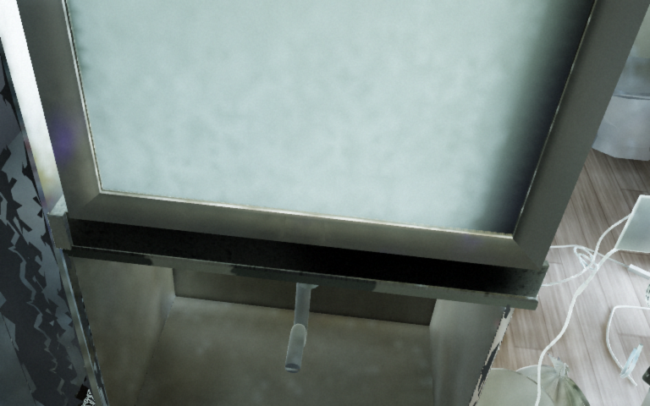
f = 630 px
<question>depth from camera for point 545,401</question>
<answer>164.5 cm from the camera.</answer>
<question>how far away is point 404,25 from the camera in this shot</question>
<answer>Maybe 84.8 cm.</answer>
<question>Can you tell me whether point 501,308 or point 619,262 is closer to the camera?</question>
<answer>It's point 501,308.</answer>
